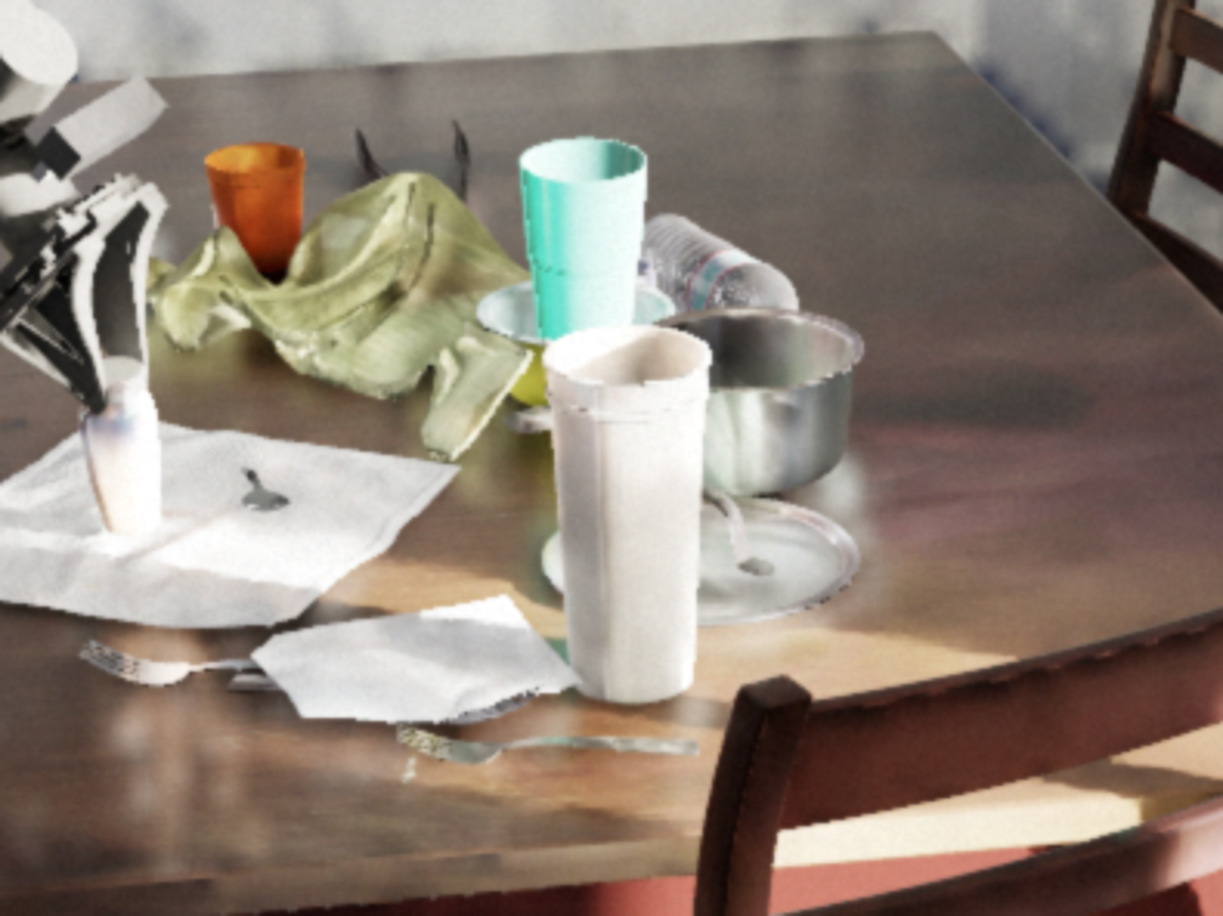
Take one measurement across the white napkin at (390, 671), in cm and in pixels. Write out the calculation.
Physical span ≈ 16.1 cm
Edges: (282, 689), (547, 646)
Span in the image = √((547 − 282)² + (689 − 646)²) = 268 px
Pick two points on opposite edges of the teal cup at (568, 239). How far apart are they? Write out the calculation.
Physical span ≈ 7.8 cm
Edges: (526, 239), (640, 239)
Span in the image = 640 − 526 = 114 px
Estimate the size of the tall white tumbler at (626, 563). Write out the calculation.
Physical span ≈ 21.1 cm
Edges: (626, 324), (626, 701)
Span in the image = 701 − 324 = 377 px
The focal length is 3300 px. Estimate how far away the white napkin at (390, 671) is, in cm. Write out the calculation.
Depth = focal length × physical span / span in the image = 3300 × 16.1 / 268 = 198.2 cm
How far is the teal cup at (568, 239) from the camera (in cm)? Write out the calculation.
Depth = focal length × physical span / span in the image = 3300 × 7.8 / 114 = 225.8 cm
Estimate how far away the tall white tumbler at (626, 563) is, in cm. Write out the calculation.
Depth = focal length × physical span / span in the image = 3300 × 21.1 / 377 = 184.7 cm
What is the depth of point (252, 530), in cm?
208.5
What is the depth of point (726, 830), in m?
1.491
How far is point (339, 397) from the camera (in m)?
2.308
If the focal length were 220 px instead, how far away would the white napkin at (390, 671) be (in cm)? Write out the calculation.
Depth = focal length × physical span / span in the image = 220 × 16.1 / 268 = 13.2 cm
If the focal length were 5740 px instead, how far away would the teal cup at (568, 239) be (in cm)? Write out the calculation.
Depth = focal length × physical span / span in the image = 5740 × 7.8 / 114 = 392.7 cm
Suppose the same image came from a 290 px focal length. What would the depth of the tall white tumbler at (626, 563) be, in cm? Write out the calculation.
Depth = focal length × physical span / span in the image = 290 × 21.1 / 377 = 16.2 cm
